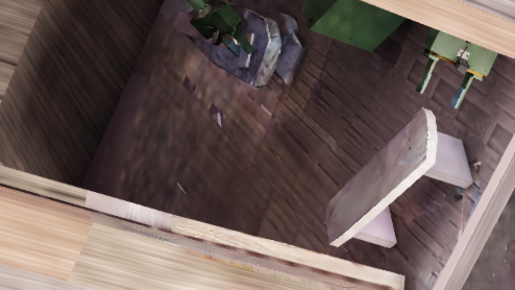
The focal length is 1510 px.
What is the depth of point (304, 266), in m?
3.289
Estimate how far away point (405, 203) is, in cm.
353.9
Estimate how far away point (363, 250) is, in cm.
363.5
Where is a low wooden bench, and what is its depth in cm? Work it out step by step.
Location: (406, 160)
Endpoints: (355, 237), (454, 137)
Apparent span = sqrt((454 - 355)^2 + (237 - 137)^2) = 141 px
Real span ≈ 32.9 cm
Distance = focal length * real span / apparent span = 1510 * 32.9 / 141 = 352.3 cm
